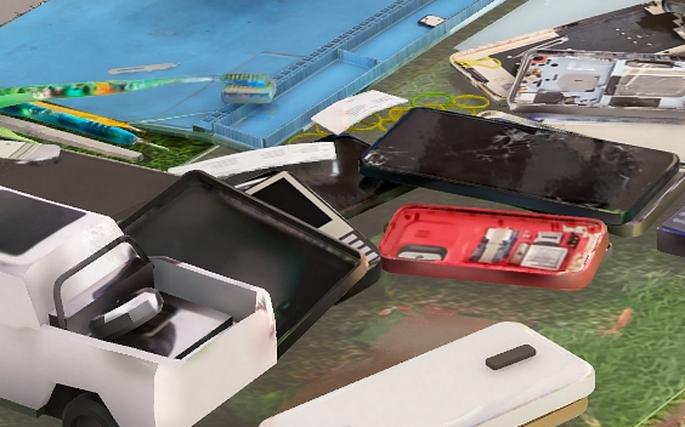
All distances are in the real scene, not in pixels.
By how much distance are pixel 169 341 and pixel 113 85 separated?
14.32 inches

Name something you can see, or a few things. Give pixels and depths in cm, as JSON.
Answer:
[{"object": "cracked black phone", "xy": [492, 161], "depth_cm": 190.1}, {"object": "red phone", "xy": [552, 255], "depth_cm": 181.6}]

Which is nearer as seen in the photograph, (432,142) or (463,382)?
(463,382)

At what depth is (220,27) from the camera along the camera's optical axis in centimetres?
214.3

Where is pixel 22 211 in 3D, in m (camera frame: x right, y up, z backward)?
(-0.156, 0.001, -1.731)

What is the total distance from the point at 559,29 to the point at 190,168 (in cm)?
26.6

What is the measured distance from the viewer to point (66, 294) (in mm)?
1691

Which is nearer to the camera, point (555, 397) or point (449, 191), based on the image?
point (555, 397)

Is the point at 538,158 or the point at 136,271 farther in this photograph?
the point at 538,158

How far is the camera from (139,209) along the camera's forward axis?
1.881 meters

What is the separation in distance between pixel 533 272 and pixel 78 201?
26.6cm

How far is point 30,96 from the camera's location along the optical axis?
202.6cm

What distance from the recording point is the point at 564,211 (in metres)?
1.858

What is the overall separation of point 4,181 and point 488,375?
0.367 metres

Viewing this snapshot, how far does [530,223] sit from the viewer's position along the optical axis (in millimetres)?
1839

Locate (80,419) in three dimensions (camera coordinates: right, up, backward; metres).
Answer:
(-0.124, -0.098, -1.678)

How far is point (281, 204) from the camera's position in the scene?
6.159 ft

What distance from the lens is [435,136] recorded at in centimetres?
193.0
